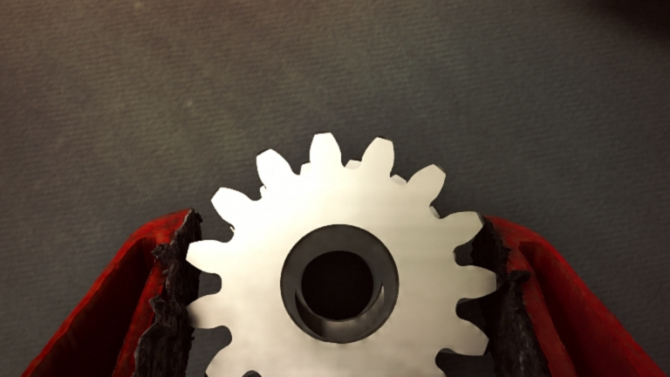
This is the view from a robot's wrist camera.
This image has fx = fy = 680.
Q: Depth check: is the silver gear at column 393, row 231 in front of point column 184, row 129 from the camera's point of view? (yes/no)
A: Yes
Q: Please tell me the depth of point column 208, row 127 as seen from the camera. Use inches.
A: That's 5.9 in.
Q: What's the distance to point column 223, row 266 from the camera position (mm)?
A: Approximately 91 mm.
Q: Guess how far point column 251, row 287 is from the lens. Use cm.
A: 9.0 cm.
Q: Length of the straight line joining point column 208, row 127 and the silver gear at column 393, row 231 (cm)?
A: Estimated: 7.1 cm.
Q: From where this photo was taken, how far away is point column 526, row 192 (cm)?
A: 14.6 cm or so.
